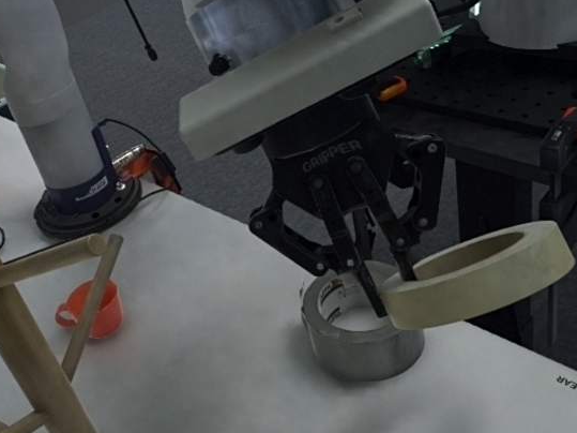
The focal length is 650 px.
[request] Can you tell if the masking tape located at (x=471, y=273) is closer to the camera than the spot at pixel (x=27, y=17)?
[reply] Yes
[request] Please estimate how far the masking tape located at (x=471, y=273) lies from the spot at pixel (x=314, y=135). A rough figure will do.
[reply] 12 cm
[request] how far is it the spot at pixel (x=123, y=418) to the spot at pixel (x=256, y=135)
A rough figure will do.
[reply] 38 cm
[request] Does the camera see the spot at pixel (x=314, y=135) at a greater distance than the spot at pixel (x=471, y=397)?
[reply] No
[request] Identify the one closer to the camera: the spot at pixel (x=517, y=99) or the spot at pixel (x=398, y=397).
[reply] The spot at pixel (x=398, y=397)
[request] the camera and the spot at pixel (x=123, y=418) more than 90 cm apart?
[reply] No
